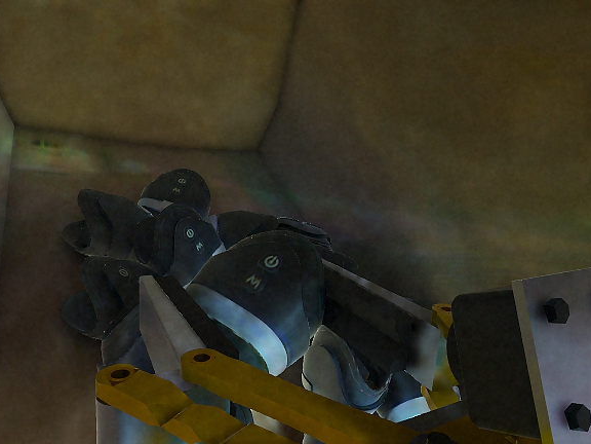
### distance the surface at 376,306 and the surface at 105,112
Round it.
43 centimeters

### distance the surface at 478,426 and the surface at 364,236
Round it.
33 centimeters

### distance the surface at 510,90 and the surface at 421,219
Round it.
11 centimeters

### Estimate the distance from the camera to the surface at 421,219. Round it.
35 centimeters

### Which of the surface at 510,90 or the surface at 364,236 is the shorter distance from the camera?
The surface at 510,90

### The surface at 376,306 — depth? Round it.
17 centimeters

